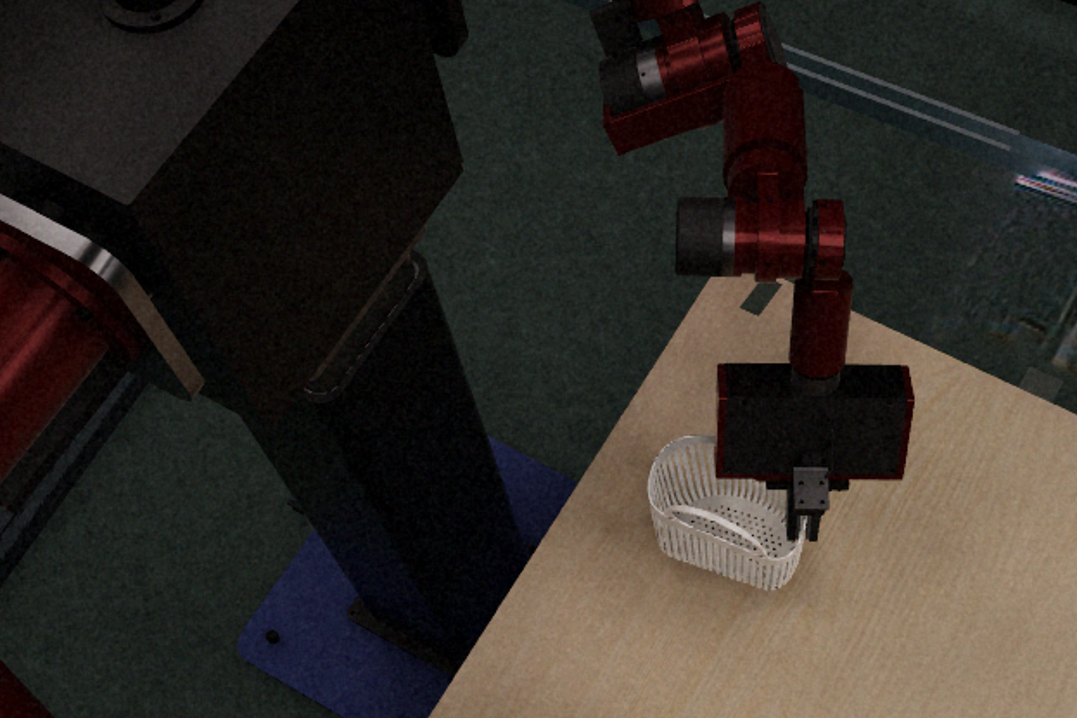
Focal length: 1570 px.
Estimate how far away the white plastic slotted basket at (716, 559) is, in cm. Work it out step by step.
Actual span ≈ 14.9 cm
Opposite edges: (648, 480), (803, 535)
Span in pixels = √((803 - 648)² + (535 - 480)²) = 164 px
Depth = focal length × actual span / span in pixels = 1570 × 14.9 / 164 = 142.6 cm
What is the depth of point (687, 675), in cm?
137.6
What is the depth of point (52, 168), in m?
0.965
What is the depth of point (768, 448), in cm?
122.7
